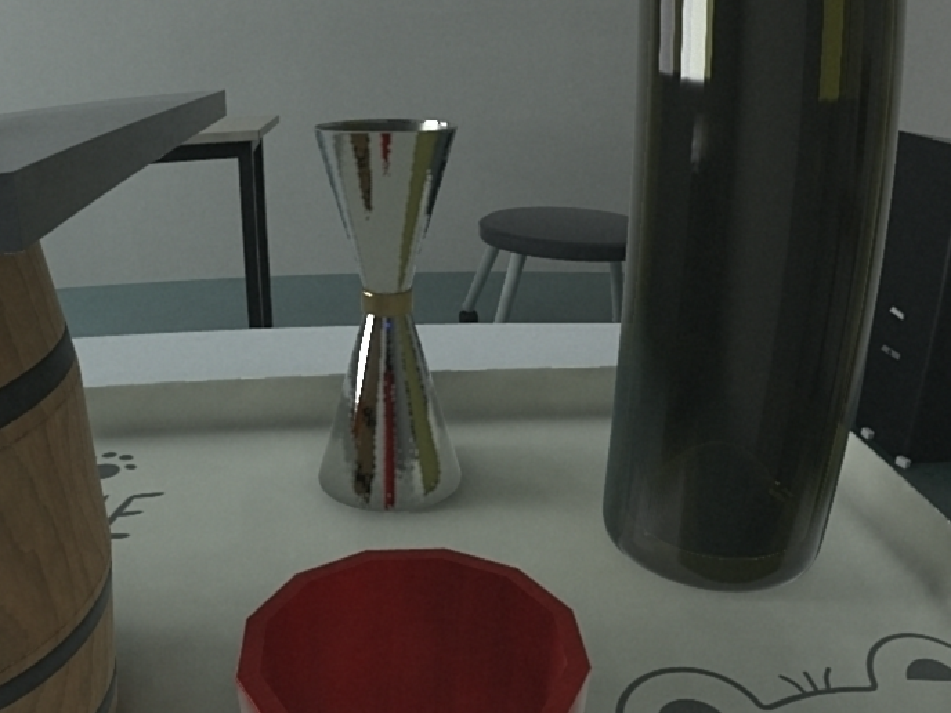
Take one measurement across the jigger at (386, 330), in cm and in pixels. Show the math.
Actual size ≈ 12.3 cm
Opposite edges: (384, 118), (389, 512)
Size in pixels = √((389 - 384)² + (512 - 118)²) = 394 px
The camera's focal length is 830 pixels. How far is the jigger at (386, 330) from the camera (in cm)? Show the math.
Distance = focal length · actual size / size in pixels = 830 · 12.3 / 394 = 25.9 cm
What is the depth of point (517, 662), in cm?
11.9
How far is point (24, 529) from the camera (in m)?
0.129
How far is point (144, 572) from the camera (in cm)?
23.0
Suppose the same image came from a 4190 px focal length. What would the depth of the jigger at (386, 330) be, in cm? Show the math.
Distance = focal length · actual size / size in pixels = 4190 · 12.3 / 394 = 130.8 cm
